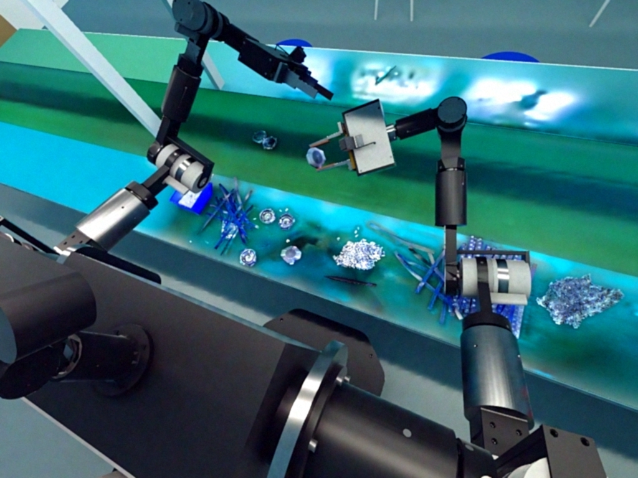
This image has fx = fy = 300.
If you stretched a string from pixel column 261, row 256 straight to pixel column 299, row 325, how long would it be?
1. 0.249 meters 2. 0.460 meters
2.
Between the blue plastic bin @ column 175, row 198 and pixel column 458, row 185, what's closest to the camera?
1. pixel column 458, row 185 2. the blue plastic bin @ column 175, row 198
1.
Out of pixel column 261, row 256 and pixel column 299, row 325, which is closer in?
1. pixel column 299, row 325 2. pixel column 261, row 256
2.
